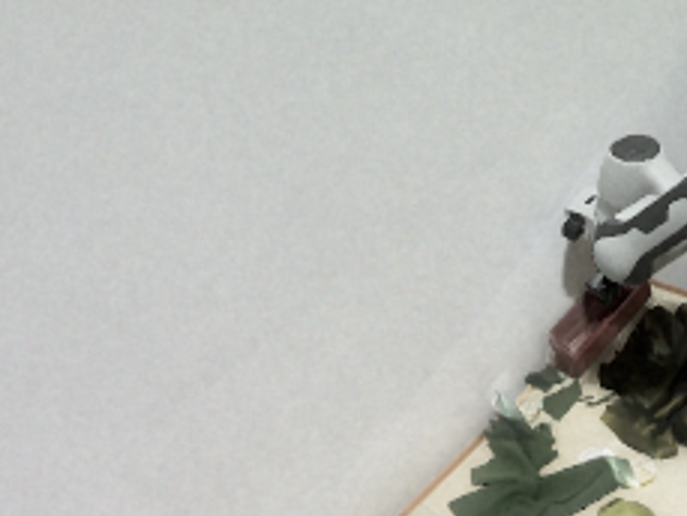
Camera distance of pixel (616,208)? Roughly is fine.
1.1 m
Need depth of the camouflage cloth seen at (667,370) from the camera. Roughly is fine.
1.2 m
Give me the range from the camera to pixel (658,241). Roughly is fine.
1.0 m
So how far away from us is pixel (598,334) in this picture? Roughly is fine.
1.4 m
